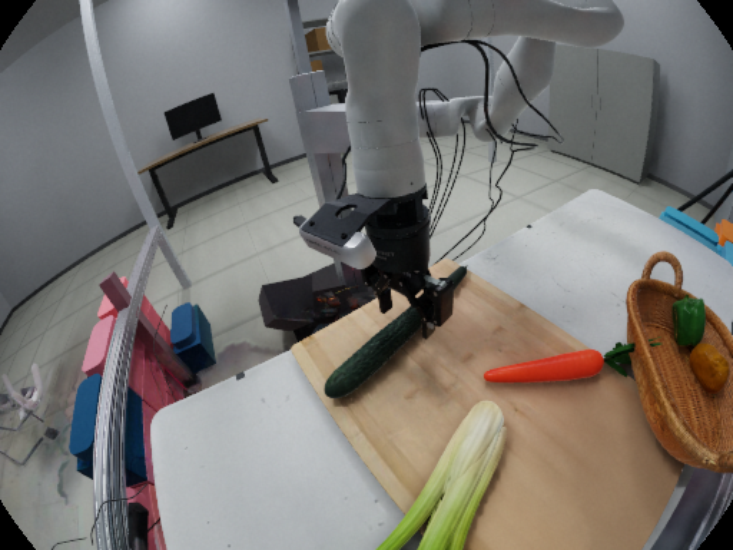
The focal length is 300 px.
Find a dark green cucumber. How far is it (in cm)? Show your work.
Pixel: (404, 322)
Endpoints: (363, 344), (382, 365)
Size in the image = √((382 − 363)² + (365 − 344)²) = 28 px
Physical size ≈ 3.8 cm
Depth = focal length × physical size ÷ size in the image = 300 × 3.8 ÷ 28 = 40.7 cm
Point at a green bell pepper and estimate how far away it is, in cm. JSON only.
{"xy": [695, 324], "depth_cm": 26.1}
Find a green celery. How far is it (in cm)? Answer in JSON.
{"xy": [444, 527], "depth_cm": 20.7}
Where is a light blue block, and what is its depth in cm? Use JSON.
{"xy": [697, 225], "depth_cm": 59.1}
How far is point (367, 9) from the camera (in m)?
0.162
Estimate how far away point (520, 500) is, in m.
0.228
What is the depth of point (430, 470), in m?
0.283
